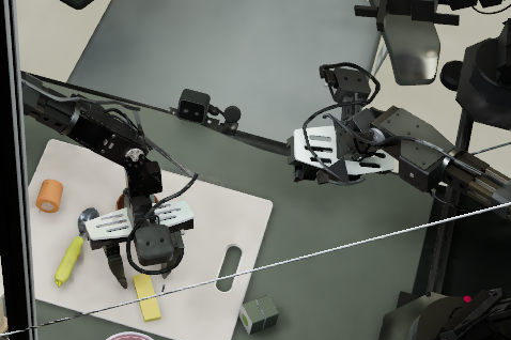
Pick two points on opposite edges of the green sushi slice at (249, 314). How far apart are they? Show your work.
Actual size: about 4.7 cm
Opposite edges: (244, 303), (258, 331)
Size in the image = sqrt((258 - 244)^2 + (331 - 303)^2) = 31 px
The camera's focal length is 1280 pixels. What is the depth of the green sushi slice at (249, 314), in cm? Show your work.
Depth = focal length * actual size / size in the image = 1280 * 4.7 / 31 = 194.1 cm
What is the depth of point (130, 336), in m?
1.718
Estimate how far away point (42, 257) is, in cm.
188.7
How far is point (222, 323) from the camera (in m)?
1.855
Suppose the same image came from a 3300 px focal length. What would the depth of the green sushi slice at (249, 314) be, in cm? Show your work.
Depth = focal length * actual size / size in the image = 3300 * 4.7 / 31 = 500.3 cm
